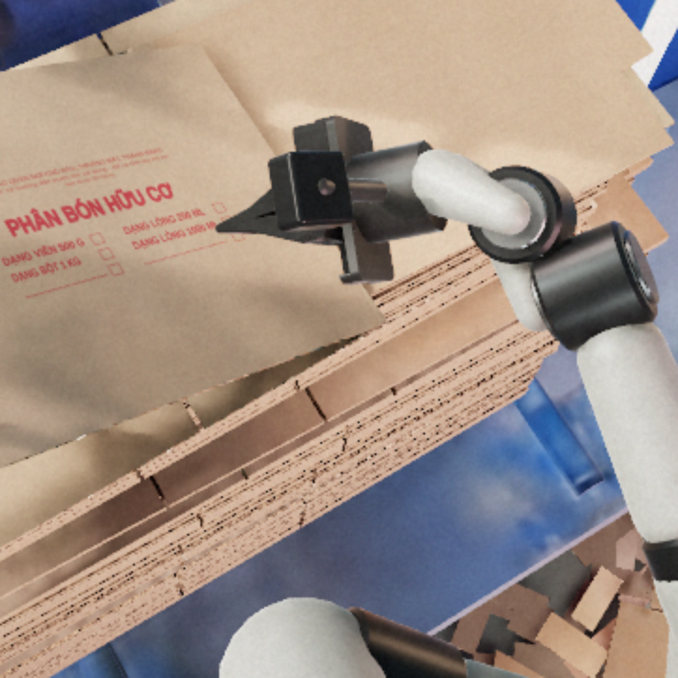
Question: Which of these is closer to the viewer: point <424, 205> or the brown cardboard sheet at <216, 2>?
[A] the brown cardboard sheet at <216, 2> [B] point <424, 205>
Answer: B

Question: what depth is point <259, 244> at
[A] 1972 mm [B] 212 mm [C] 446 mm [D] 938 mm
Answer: D

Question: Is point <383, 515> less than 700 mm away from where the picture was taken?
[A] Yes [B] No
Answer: B

